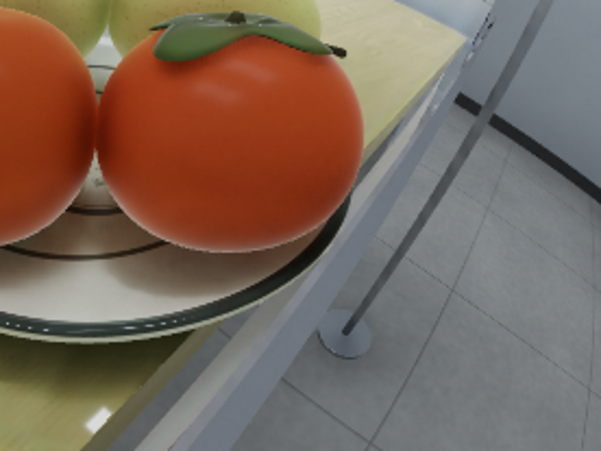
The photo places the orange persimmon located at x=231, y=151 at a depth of 8 centimetres.
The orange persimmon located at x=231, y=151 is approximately 6 centimetres in width.
